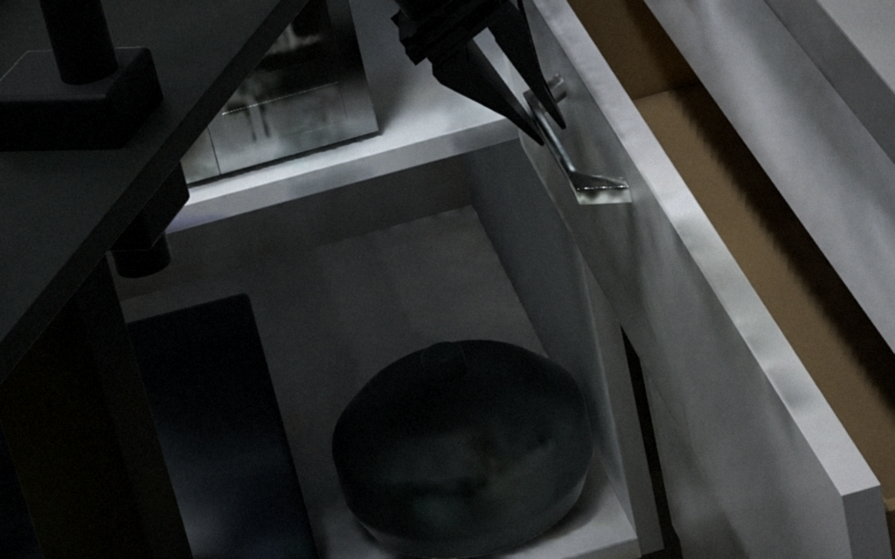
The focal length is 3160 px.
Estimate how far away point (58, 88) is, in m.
1.403
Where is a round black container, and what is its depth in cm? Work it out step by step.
Position in the image: (499, 445)
Edge pixels: (338, 479), (588, 417)
Span in the image = √((588 - 338)² + (479 - 417)²) = 258 px
Actual span ≈ 20.1 cm
Depth = focal length × actual span / span in the image = 3160 × 20.1 / 258 = 246.2 cm
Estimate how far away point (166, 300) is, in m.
2.923
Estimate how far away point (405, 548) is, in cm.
246.0
